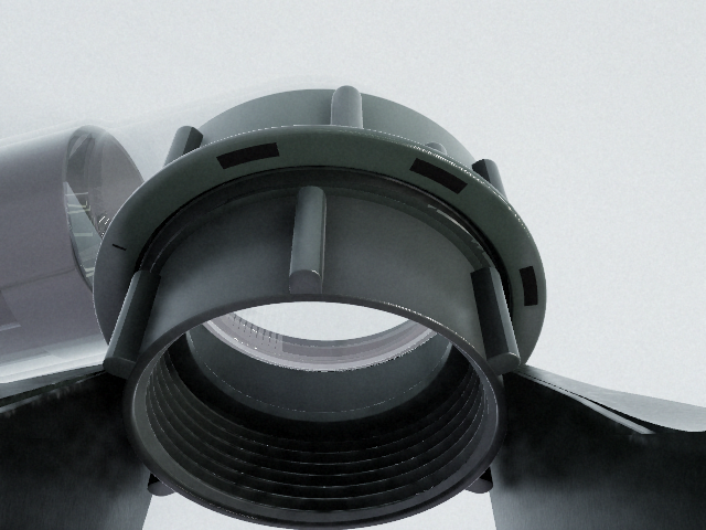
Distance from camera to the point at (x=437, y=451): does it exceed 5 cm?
Yes.
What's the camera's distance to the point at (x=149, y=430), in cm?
Approx. 9.6 cm.
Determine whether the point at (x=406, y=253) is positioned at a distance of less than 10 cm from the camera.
Yes.
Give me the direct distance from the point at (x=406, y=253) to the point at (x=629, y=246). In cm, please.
Approx. 20.6 cm.
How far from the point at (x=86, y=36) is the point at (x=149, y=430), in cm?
Approx. 12.9 cm.
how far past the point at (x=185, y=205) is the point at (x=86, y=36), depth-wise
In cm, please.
Approx. 8.8 cm.
